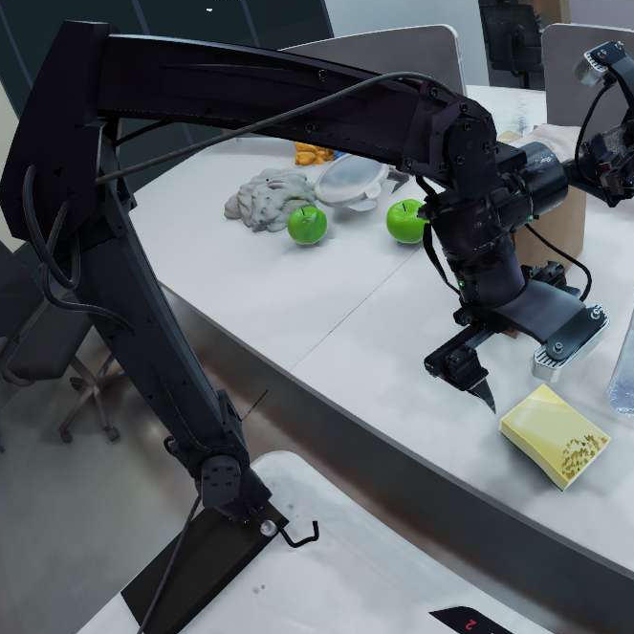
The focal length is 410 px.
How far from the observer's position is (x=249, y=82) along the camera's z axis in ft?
0.661

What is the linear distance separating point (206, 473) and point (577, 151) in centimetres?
41.2

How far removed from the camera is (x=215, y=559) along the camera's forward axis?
1.267 ft

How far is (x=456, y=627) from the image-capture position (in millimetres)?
282

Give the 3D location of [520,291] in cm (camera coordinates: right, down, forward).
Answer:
(16.3, -2.2, 30.5)

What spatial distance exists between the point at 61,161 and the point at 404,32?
2.950 feet

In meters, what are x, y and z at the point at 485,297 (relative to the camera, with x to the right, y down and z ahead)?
(0.133, -0.016, 0.310)

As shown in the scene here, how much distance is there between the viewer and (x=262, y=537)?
393 mm

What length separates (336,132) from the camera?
23.0 cm

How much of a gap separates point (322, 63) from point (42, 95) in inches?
5.88

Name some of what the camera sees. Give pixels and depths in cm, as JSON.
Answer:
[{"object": "chair", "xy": [48, 347], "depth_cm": 145.6}, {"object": "round food container", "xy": [357, 200], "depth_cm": 76.2}]

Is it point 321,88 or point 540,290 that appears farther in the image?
point 540,290

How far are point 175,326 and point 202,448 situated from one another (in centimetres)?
10.3

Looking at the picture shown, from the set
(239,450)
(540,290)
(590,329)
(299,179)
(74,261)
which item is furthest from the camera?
(299,179)

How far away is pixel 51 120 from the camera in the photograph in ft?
0.522

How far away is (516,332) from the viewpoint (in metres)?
0.491

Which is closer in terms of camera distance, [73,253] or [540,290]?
[73,253]

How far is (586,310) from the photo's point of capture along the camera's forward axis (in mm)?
259
